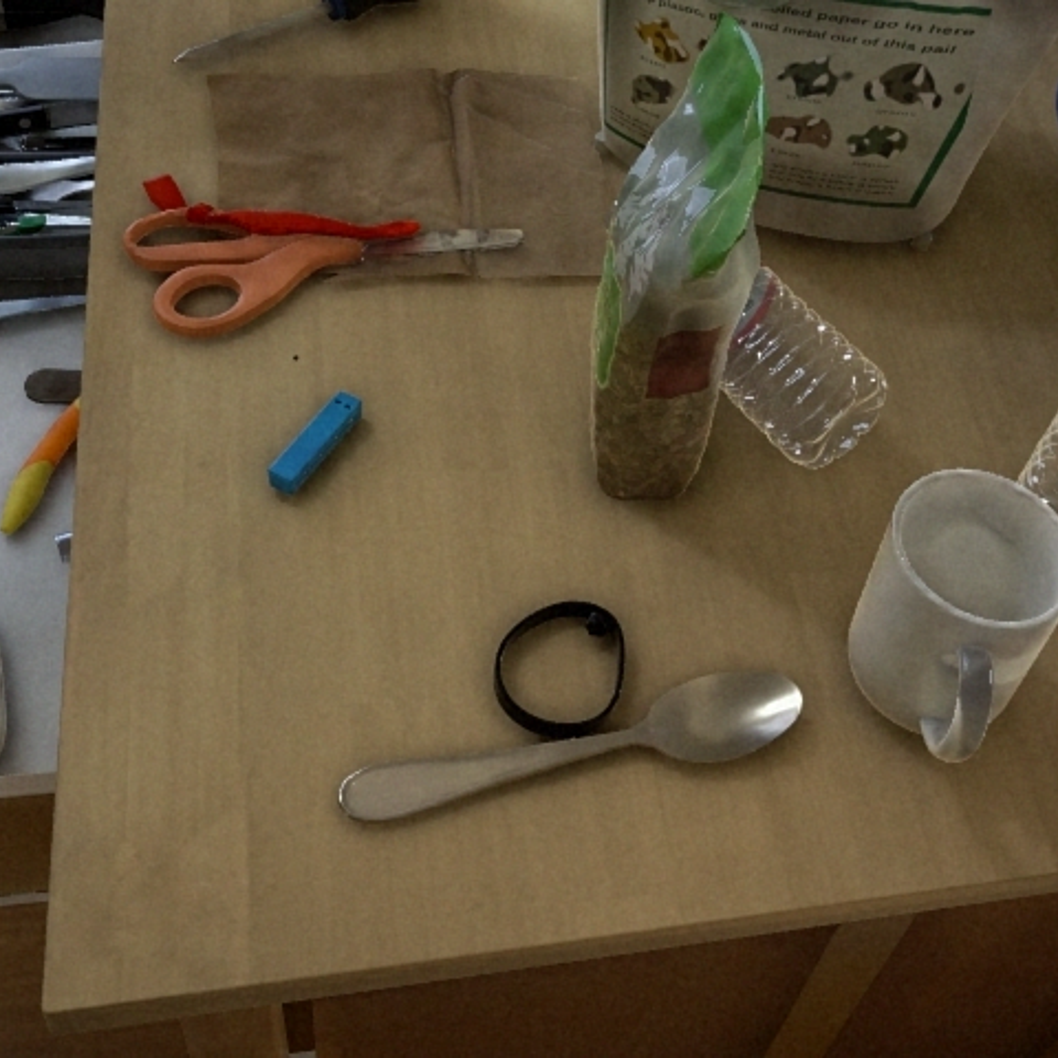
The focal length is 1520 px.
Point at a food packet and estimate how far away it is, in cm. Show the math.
Pixel: (646, 355)
Endpoints: (636, 499), (728, 15)
Apparent size = √((728 − 636)² + (499 − 15)²) = 493 px
Actual size ≈ 22.0 cm
Distance = focal length × actual size ÷ apparent size = 1520 × 22.0 ÷ 493 = 67.8 cm
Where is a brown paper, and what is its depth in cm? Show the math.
Pixel: (450, 170)
Endpoints: (218, 176), (603, 172)
Apparent size = √((603 − 218)² + (176 − 172)²) = 385 px
Actual size ≈ 20.6 cm
Distance = focal length × actual size ÷ apparent size = 1520 × 20.6 ÷ 385 = 81.3 cm
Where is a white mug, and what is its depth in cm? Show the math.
Pixel: (964, 605)
Endpoints: (883, 713), (1024, 487)
Apparent size = √((1024 − 883)² + (713 − 487)²) = 266 px
Actual size ≈ 11.3 cm
Distance = focal length × actual size ÷ apparent size = 1520 × 11.3 ÷ 266 = 64.6 cm
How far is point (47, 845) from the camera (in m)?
0.71
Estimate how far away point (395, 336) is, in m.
0.76
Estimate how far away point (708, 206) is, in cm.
59.2
